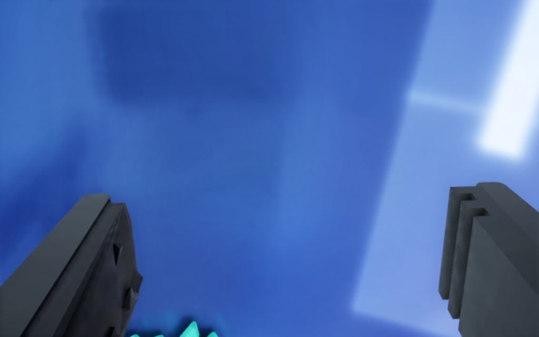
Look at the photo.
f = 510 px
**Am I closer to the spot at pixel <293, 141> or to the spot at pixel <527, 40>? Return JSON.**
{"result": "spot at pixel <293, 141>"}

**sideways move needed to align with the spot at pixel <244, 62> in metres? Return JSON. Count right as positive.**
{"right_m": -0.008}

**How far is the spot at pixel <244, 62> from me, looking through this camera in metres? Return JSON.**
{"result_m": 0.103}

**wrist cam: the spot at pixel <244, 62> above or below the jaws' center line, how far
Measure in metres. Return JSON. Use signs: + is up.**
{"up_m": 0.016}

